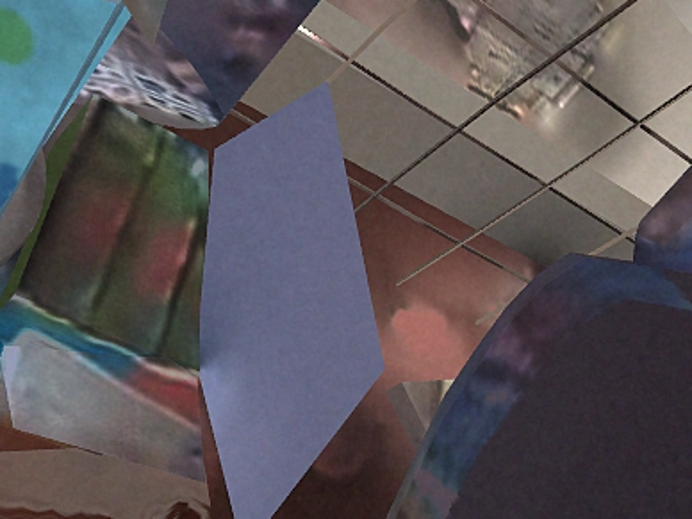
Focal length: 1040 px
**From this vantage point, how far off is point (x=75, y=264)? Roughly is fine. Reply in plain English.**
The photo places point (x=75, y=264) at a depth of 36 cm.

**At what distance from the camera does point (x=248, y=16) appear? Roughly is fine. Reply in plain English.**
From where the picture was taken, point (x=248, y=16) is about 38 cm away.

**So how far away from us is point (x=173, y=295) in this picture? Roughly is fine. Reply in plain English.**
As far as I can tell, point (x=173, y=295) is 38 cm from the camera.

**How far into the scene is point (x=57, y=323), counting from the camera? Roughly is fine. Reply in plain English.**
Seen from the camera, point (x=57, y=323) lies at a depth of 35 cm.

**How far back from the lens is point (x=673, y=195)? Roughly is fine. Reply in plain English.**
Point (x=673, y=195) sits 19 cm from the camera.

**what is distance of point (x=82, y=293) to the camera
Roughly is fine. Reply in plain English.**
Along the camera's viewing axis, point (x=82, y=293) is 35 cm out.

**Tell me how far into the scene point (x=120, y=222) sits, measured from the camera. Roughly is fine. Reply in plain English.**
The distance from the camera to point (x=120, y=222) is 38 cm.

